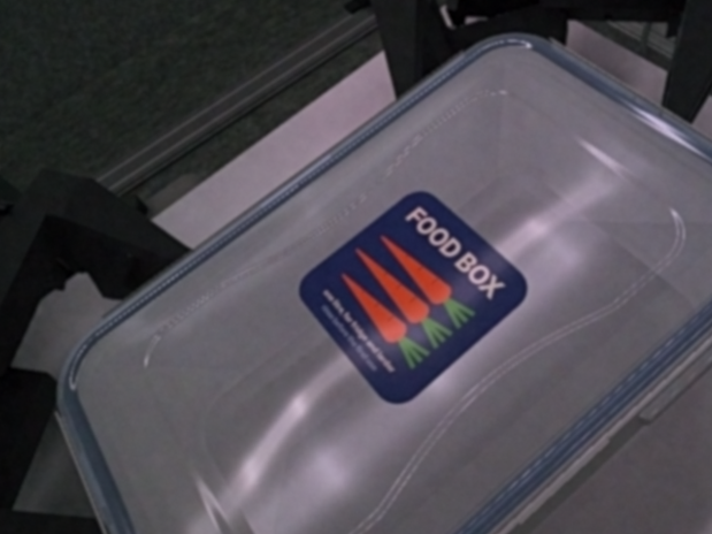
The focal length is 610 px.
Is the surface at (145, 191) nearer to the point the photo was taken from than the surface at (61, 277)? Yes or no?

No.

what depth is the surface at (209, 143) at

Approx. 1.25 m.

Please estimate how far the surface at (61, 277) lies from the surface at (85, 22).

Approx. 1.55 m.

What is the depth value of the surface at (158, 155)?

Approx. 1.24 m.

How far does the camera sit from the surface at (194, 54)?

Approx. 1.41 m.

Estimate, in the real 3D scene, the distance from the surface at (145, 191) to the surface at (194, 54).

Approx. 0.38 m.

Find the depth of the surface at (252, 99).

Approx. 1.26 m.

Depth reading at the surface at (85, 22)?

Approx. 1.59 m.

